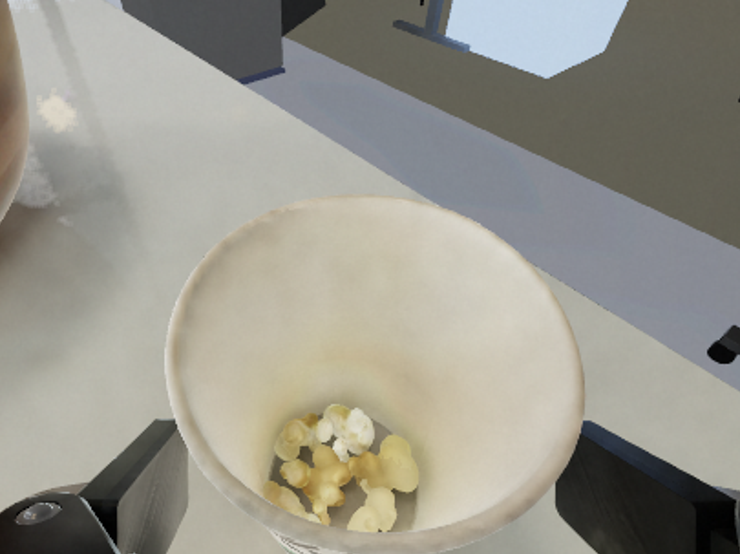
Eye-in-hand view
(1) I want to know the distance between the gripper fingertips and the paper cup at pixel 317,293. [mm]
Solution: Around 46 millimetres, I'd say.
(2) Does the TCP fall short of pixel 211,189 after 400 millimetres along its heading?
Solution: no
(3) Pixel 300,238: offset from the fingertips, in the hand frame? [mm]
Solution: Looks like 17 millimetres left, 53 millimetres up and 9 millimetres forward.
